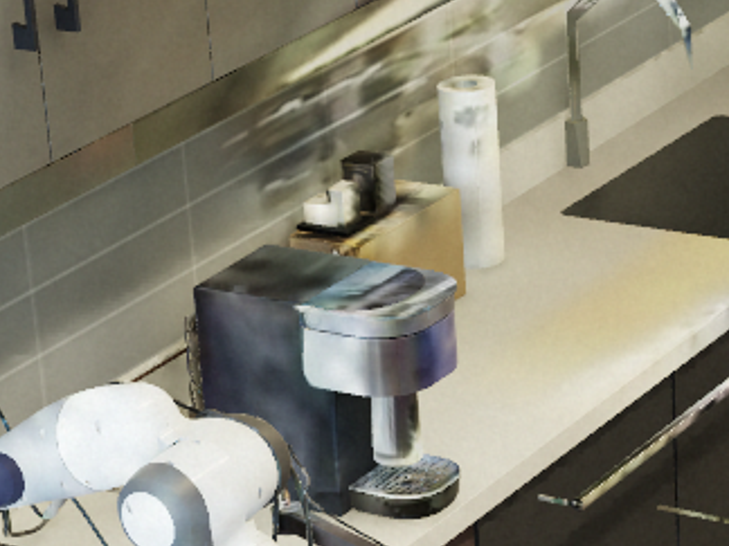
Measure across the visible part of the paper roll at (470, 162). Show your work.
True size ≈ 33.3 cm
Opposite edges: (465, 76), (477, 269)
Size in pixels = √((477 - 465)² + (269 - 76)²) = 193 px
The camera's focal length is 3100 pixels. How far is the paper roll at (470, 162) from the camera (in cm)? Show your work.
Distance = focal length · true size / size in pixels = 3100 · 33.3 / 193 = 534.9 cm
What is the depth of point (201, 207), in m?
4.918
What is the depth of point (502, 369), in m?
4.942
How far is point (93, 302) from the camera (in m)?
4.734
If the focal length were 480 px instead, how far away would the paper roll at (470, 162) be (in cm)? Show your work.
Distance = focal length · true size / size in pixels = 480 · 33.3 / 193 = 82.8 cm
